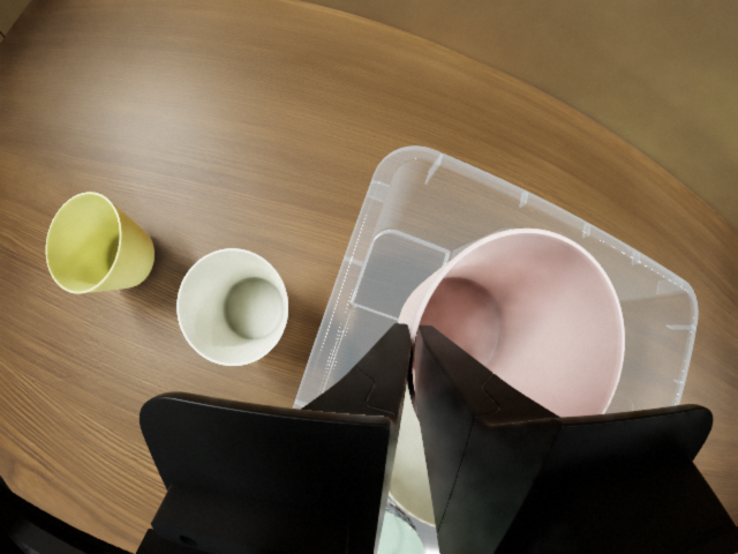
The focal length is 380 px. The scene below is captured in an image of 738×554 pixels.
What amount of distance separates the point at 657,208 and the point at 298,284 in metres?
0.45

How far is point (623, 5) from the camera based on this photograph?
21.0cm

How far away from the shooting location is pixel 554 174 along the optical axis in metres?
0.36

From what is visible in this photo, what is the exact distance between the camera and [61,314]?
290 millimetres

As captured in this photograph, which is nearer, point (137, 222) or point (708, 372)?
point (137, 222)

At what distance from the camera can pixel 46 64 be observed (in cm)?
30.6

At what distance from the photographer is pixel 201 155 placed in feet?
1.05

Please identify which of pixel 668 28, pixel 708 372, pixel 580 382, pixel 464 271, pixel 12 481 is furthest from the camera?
pixel 708 372

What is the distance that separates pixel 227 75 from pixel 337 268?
0.23 metres

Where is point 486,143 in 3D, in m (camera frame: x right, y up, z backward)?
(0.119, 0.136, -0.356)

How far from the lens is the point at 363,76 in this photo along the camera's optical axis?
34.8 cm

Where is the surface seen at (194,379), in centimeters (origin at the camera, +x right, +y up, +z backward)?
(-15.5, -9.1, -30.3)

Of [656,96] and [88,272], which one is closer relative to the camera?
[88,272]

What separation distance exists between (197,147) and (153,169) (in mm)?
49

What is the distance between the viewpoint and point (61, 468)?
0.891 ft

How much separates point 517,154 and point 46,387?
55.2cm

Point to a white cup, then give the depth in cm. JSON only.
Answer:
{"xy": [246, 326], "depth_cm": 31.0}

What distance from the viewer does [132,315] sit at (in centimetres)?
30.0

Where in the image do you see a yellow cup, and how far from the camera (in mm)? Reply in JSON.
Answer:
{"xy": [108, 242], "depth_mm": 297}
